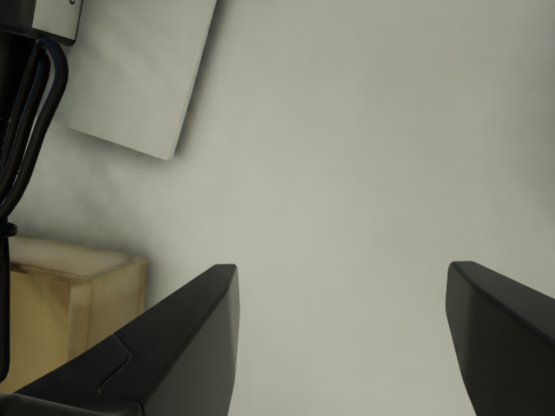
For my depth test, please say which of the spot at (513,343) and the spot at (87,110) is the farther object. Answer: spot at (87,110)
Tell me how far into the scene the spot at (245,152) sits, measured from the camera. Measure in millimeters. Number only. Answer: 241
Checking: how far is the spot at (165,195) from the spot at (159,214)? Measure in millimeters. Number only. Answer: 9
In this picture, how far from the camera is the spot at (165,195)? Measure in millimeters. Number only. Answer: 252
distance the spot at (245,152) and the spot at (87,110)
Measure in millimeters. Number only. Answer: 64
